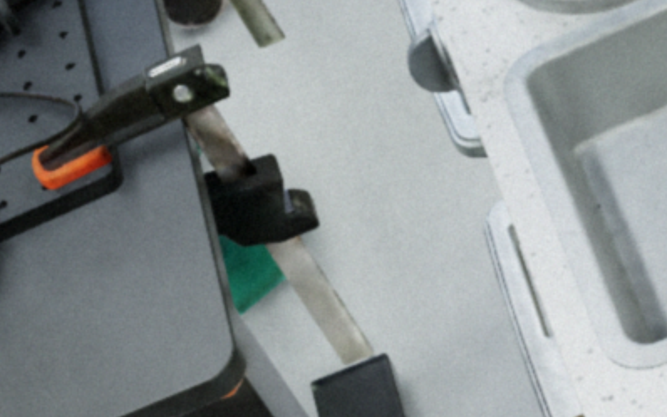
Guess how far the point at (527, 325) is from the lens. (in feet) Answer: It's about 5.4 feet away.
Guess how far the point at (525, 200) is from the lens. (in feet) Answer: It's about 5.0 feet away.
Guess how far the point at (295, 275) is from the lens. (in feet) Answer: It's about 4.8 feet away.
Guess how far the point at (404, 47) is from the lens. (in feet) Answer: It's about 8.1 feet away.
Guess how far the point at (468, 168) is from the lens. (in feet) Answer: It's about 7.7 feet away.
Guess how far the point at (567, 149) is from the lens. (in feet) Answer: It's about 5.3 feet away.
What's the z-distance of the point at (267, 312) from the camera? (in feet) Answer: Its depth is about 7.6 feet.
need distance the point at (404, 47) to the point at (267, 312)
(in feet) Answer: Roughly 1.0 feet in a straight line.
